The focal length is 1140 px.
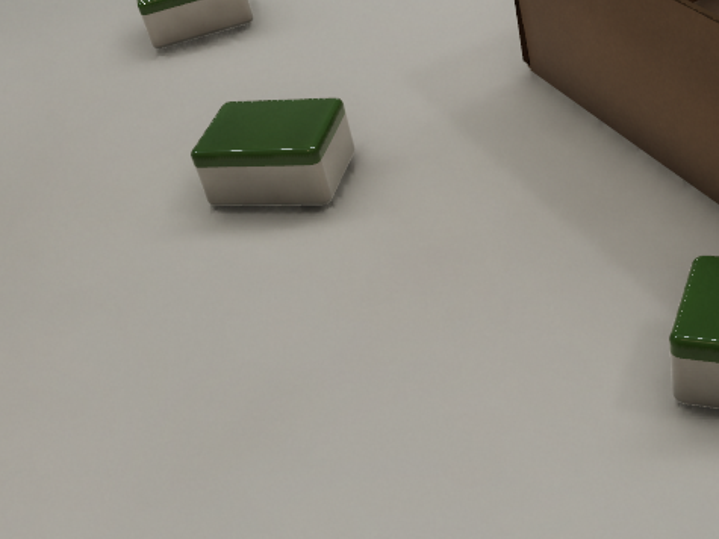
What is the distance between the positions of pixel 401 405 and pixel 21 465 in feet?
0.33

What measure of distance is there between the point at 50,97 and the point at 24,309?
14.1 centimetres

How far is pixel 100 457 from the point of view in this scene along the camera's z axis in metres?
0.30

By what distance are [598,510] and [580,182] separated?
128 millimetres

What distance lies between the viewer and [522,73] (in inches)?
16.07

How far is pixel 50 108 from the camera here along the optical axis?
1.525ft

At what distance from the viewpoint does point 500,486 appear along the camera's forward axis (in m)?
0.26

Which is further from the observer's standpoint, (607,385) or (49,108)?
(49,108)

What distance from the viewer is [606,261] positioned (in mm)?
317

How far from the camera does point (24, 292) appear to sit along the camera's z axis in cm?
36.7

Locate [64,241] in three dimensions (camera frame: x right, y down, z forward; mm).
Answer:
(-97, -9, 386)

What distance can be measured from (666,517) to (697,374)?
3.5 cm

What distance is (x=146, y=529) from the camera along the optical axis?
0.28 meters

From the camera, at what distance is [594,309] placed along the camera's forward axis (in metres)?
0.30

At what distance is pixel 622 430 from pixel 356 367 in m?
0.07

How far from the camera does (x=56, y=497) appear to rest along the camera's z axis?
29.3 centimetres

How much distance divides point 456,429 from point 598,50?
0.450 feet

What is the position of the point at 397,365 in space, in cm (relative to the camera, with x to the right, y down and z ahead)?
(1.0, 2.5, 30.3)

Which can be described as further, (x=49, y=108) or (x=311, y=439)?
(x=49, y=108)

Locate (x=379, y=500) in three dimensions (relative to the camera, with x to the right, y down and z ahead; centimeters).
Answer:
(0.5, 5.4, 26.8)
